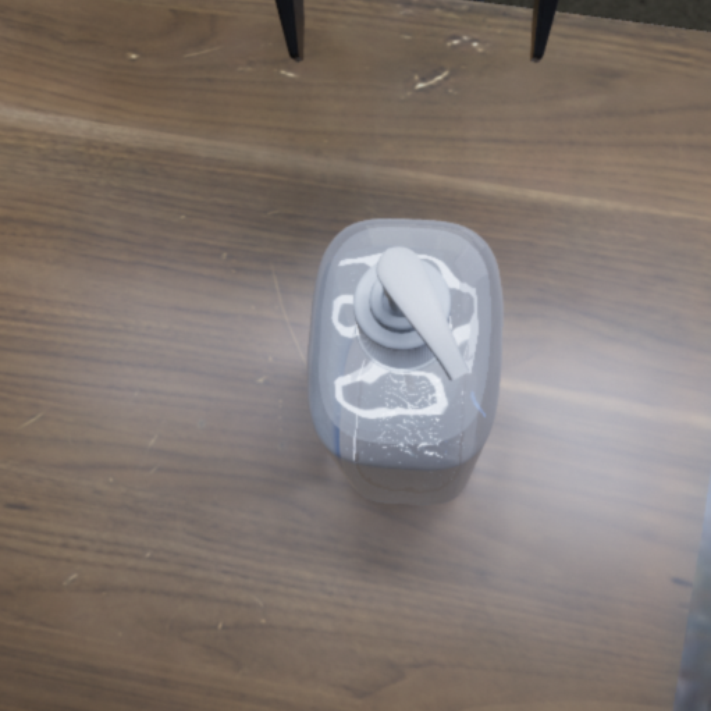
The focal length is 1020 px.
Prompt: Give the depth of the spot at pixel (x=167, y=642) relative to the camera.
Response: about 52.4cm

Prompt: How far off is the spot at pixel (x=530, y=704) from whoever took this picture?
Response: about 50.7cm

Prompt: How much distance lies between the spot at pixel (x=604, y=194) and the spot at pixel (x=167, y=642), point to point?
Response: about 33.2cm

